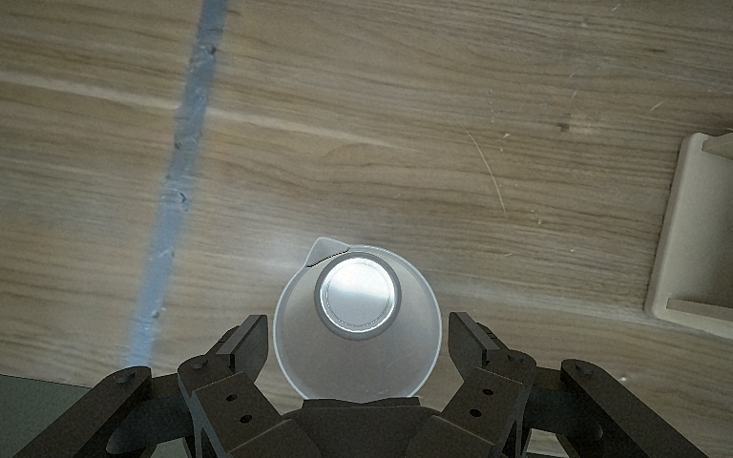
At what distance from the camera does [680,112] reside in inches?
9.59

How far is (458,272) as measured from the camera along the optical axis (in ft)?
0.758

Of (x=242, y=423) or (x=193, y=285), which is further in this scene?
(x=193, y=285)

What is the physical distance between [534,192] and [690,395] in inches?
7.78

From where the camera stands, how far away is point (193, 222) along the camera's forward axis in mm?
228

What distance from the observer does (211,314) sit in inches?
8.82

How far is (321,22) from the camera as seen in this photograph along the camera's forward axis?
23.9cm

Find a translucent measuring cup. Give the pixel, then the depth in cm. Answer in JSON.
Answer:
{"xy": [344, 304], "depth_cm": 22.5}

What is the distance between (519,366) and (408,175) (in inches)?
6.55

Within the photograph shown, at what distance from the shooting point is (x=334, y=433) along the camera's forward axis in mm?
67

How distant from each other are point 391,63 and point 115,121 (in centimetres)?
22.0

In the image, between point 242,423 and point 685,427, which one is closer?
point 242,423

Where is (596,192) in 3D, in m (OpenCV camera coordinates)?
(0.184, -0.029, 0.238)

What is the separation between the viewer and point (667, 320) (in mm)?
224

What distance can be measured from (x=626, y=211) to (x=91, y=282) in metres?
0.418

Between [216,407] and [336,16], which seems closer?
[216,407]

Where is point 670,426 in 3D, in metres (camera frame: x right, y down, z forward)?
(0.070, 0.045, 0.068)

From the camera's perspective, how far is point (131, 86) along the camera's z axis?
232 millimetres
